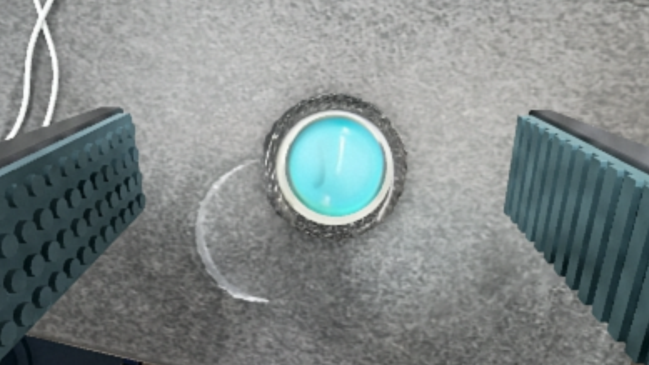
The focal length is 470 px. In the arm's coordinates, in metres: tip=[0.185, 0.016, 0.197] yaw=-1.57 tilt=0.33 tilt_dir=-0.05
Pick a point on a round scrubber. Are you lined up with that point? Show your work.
Round scrubber: pixel (314, 144)
Going straight down, the gripper lands at: (324, 165)
Error right in the image ≈ -0.006 m
Error up in the image ≈ 0.011 m
Image right, in the arm's axes = (cos(yaw), sin(yaw)) = (cos(-1.57), sin(-1.57)) = (0.001, -1.000)
Image up, in the arm's axes = (-sin(yaw), cos(yaw)) = (1.000, 0.001)
Move = error right × image right + error up × image up = -0.006 × (0.001, -1.000) + 0.011 × (1.000, 0.001) = (0.011, 0.006) m
Goal = tip + move = (0.185, 0.016) + (0.011, 0.006) = (0.196, 0.022) m
Distance to move = √(0.011² + 0.006²) = 0.013 m
Lined up (within 0.02 m)? 0.013 < 0.02, so yes
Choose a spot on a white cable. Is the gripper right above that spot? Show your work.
White cable: pixel (30, 45)
Going straight down, the gripper lands at: (324, 165)
Error right in the image ≈ -0.175 m
Error up in the image ≈ 0.071 m
Image right, in the arm's axes = (cos(yaw), sin(yaw)) = (cos(-1.57), sin(-1.57)) = (0.001, -1.000)
Image up, in the arm's axes = (-sin(yaw), cos(yaw)) = (1.000, 0.001)
Move = error right × image right + error up × image up = -0.175 × (0.001, -1.000) + 0.071 × (1.000, 0.001) = (0.071, 0.175) m
Goal = tip + move = (0.185, 0.016) + (0.071, 0.175) = (0.256, 0.191) m
Distance to move = √(0.071² + 0.175²) = 0.189 m
Lined up (within 0.02 m)? 0.189 ≥ 0.02, so no
